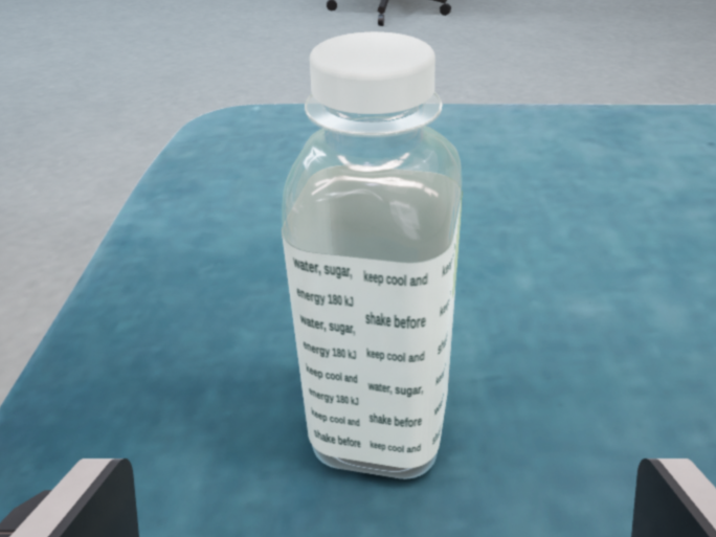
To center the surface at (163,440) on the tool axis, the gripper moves 106 millimeters left and 83 millimeters down.
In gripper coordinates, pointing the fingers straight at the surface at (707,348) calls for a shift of 175 millimeters right and 55 millimeters down.
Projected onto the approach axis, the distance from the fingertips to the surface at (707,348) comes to 229 millimeters.
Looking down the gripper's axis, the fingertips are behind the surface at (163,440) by 176 millimeters.
